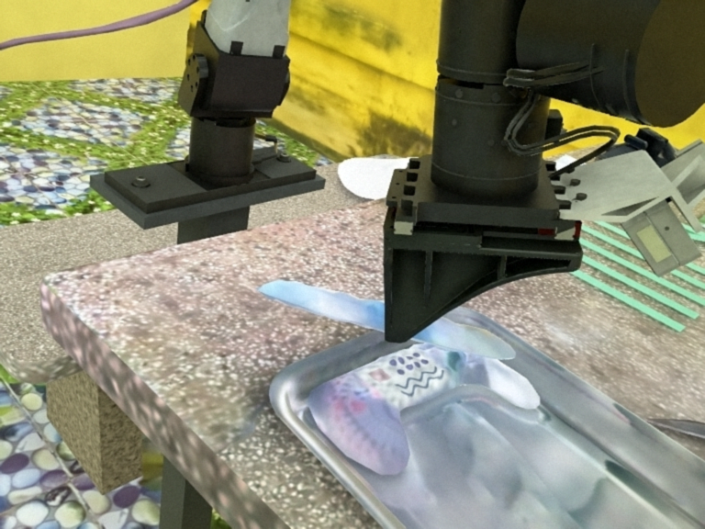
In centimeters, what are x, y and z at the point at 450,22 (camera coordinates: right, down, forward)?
(4.5, -11.1, 28.9)

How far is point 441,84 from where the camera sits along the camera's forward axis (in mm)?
307

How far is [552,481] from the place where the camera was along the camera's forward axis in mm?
374

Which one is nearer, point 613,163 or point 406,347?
point 613,163

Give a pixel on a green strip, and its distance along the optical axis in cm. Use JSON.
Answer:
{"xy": [655, 278], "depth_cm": 65.4}

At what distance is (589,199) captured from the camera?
1.017 feet

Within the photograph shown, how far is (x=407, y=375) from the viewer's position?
41.8 centimetres

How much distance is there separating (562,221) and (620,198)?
28 millimetres

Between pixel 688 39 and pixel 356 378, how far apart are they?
26.5 centimetres

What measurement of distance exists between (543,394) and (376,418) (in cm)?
13.5

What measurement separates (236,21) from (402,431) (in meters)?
0.351

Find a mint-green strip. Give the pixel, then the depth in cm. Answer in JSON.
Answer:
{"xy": [661, 299], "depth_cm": 61.4}

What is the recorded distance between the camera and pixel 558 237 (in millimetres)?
308

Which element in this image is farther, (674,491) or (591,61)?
(674,491)

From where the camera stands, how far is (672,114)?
9.30 inches

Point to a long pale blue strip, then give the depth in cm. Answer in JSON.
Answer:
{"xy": [373, 319], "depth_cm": 38.0}

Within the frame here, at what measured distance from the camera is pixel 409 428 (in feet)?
1.279

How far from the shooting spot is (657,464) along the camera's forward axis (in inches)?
15.42

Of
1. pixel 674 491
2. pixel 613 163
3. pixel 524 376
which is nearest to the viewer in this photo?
pixel 613 163

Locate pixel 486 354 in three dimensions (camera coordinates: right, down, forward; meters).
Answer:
(0.081, 0.054, 0.377)
